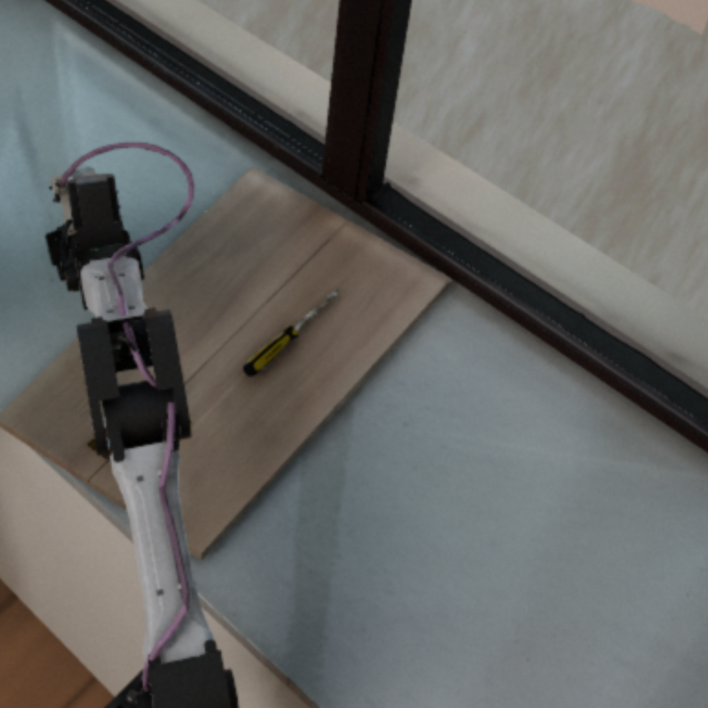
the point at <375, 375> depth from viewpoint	4.7 ft
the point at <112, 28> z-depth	5.8 ft
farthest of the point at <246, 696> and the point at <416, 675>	the point at <246, 696>
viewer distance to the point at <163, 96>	5.7 ft
